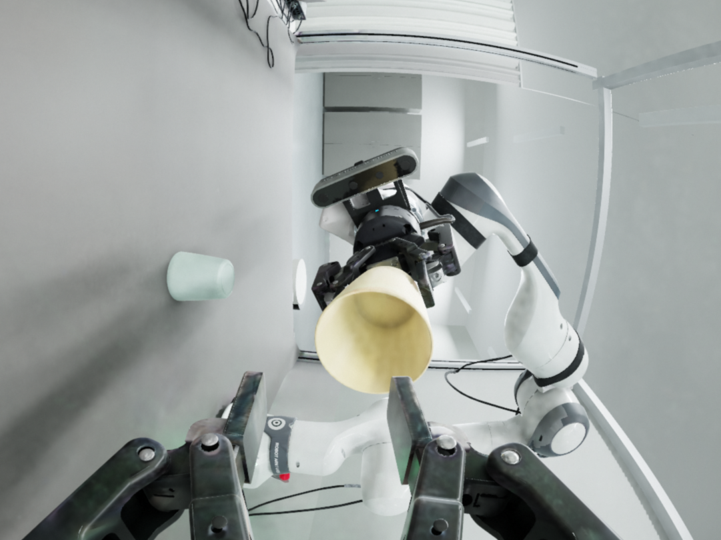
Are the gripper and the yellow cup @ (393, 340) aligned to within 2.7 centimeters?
no
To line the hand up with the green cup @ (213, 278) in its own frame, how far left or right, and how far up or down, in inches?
6 inches to the left / 2 inches down
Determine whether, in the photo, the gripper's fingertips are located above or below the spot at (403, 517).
above
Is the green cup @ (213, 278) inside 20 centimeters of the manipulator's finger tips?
no
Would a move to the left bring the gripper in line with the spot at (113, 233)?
yes
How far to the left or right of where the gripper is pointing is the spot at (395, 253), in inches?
2 inches to the right
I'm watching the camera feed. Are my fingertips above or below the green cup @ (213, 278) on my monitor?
below
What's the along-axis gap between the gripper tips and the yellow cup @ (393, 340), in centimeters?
13 centimeters
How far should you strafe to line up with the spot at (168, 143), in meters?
0.23 meters to the left
